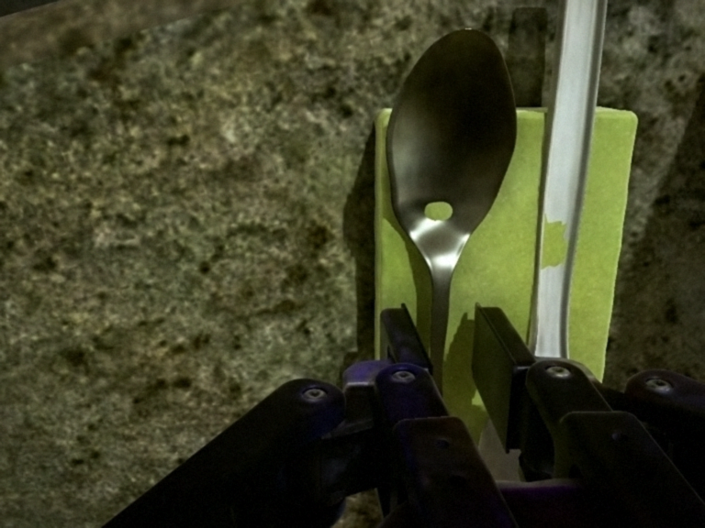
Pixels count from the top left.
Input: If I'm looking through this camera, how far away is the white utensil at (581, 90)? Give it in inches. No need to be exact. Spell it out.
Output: six inches
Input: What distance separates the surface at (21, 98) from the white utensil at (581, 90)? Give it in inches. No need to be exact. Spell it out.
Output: six inches
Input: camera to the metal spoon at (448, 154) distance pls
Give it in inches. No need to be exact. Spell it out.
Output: six inches
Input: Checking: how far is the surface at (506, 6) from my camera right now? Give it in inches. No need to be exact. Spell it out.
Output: seven inches
